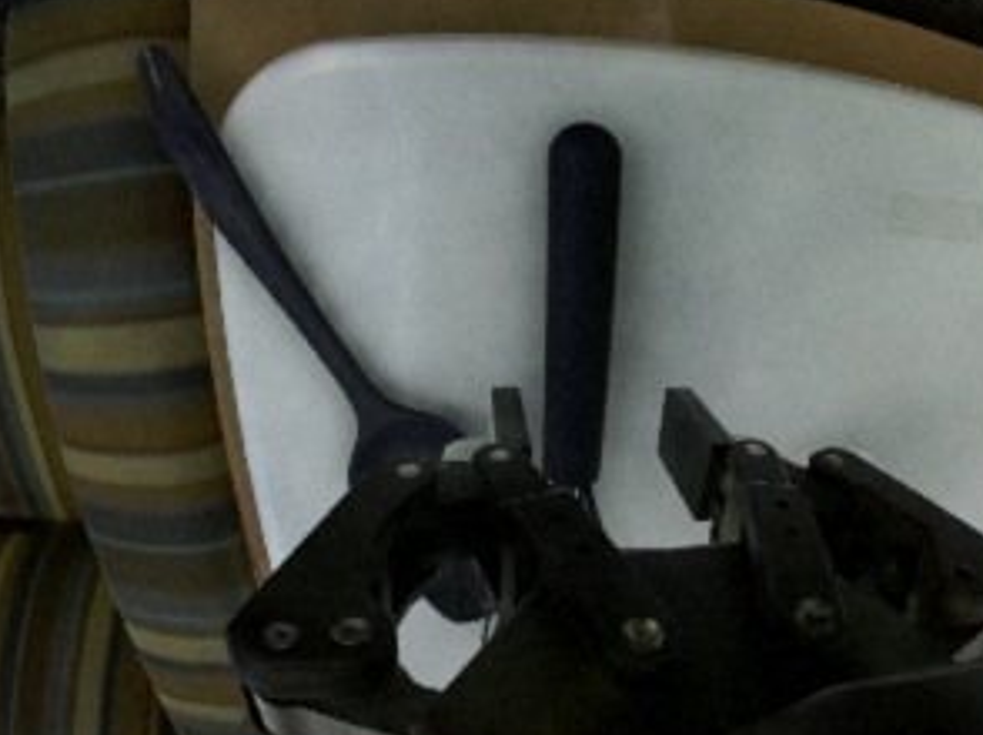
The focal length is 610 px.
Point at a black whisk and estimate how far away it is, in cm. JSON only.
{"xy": [580, 158], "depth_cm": 17.6}
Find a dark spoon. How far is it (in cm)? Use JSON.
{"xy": [165, 78], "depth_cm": 17.8}
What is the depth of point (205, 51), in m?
0.20
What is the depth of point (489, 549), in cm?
12.3
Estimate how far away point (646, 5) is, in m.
0.21
